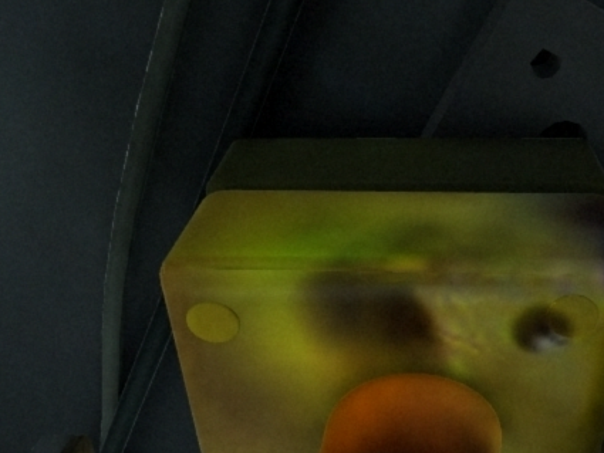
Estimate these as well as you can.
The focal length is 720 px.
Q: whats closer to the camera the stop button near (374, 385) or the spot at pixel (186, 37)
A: It's the stop button near (374, 385).
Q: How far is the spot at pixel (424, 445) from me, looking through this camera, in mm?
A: Approximately 99 millimeters.
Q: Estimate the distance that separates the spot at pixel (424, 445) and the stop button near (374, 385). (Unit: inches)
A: Roughly 0.6 inches.
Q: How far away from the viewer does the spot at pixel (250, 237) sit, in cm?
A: The spot at pixel (250, 237) sits about 11.6 centimeters away.
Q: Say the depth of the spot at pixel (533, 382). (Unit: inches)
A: That's 4.4 inches.
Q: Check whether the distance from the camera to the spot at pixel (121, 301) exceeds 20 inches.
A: No
